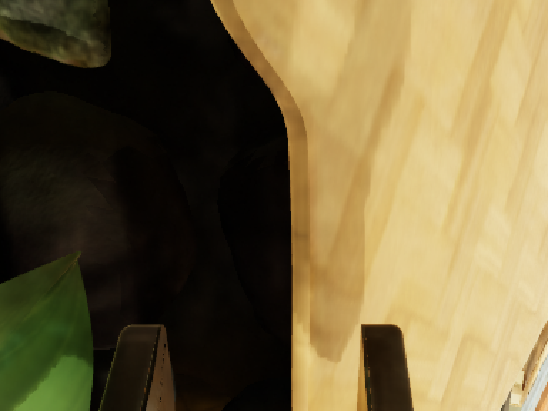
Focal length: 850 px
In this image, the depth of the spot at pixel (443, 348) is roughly 9 in.
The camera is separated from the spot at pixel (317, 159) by 5 in.
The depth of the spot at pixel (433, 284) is 8 in.
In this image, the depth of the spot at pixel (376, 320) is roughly 7 in.
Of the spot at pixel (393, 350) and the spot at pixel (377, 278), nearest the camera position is the spot at pixel (393, 350).
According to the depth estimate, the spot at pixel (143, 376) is 5 in from the camera.
